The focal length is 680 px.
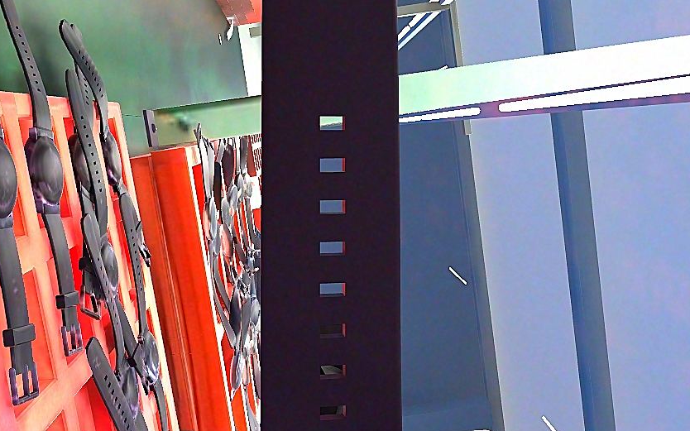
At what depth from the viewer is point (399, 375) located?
0.109 m

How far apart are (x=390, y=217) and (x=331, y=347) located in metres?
0.022

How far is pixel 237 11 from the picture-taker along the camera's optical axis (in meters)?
1.905

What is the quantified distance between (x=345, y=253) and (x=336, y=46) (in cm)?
3.2

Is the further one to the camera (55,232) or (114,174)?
(114,174)

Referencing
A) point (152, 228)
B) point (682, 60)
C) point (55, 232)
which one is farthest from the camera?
point (682, 60)

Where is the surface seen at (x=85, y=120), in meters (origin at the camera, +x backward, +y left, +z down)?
(-0.470, 0.183, -0.067)

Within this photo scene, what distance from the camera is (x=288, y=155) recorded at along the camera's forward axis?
0.102 metres

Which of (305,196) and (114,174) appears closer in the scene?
(305,196)

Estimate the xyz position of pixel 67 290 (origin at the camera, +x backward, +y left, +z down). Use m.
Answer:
(-0.400, 0.166, 0.045)

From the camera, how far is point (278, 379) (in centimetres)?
10.5

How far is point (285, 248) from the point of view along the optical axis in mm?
103

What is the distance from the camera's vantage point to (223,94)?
161.6cm

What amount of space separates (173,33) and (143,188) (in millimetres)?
476

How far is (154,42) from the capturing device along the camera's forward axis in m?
0.902

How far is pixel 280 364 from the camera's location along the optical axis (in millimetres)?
105

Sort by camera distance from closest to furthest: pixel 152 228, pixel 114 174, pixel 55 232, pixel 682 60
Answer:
pixel 55 232
pixel 114 174
pixel 152 228
pixel 682 60

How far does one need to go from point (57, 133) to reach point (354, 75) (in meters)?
0.376

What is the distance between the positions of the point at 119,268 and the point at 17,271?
0.597 feet

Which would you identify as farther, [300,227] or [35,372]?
[35,372]

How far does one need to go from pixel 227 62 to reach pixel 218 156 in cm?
103.1

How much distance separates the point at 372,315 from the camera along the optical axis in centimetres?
10.7

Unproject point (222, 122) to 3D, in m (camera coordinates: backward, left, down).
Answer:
(-0.827, 0.152, -0.114)
